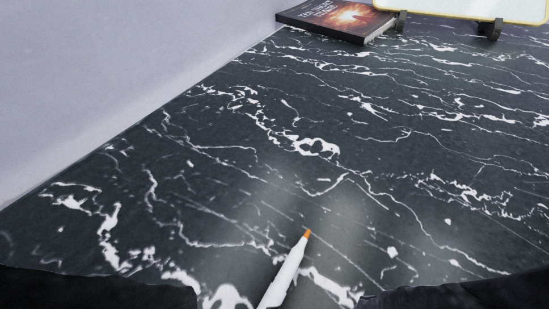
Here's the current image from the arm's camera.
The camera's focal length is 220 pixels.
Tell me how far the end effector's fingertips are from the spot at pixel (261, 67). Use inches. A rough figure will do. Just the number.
11
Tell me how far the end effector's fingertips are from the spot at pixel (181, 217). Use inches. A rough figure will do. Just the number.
4
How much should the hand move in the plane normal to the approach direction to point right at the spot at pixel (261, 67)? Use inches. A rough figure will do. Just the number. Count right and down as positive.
(-2, -5)
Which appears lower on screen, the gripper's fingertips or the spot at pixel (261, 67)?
the gripper's fingertips
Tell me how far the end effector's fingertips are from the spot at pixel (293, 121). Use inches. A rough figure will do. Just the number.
7
